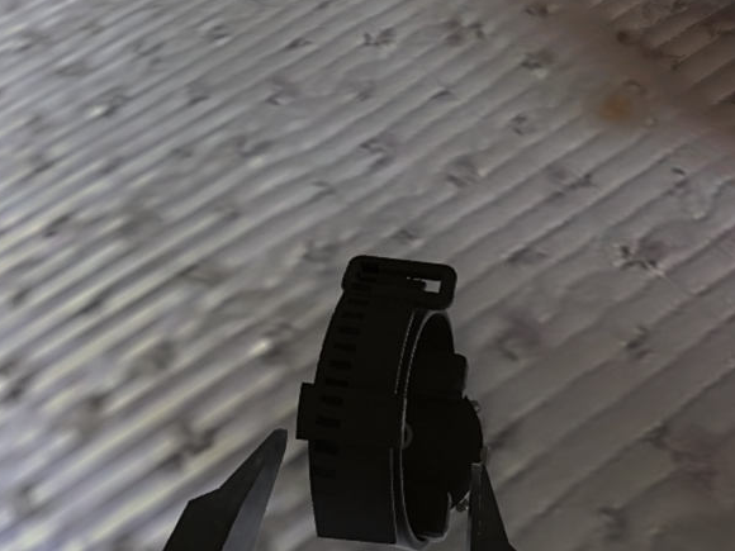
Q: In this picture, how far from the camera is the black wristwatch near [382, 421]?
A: 14.8 cm
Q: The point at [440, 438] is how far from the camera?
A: 18.9 cm
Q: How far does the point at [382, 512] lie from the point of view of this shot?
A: 15.1 cm
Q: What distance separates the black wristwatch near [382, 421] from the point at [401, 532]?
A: 3.1 cm
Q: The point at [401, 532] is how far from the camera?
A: 15.8 cm
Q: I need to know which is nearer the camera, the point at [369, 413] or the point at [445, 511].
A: the point at [369, 413]
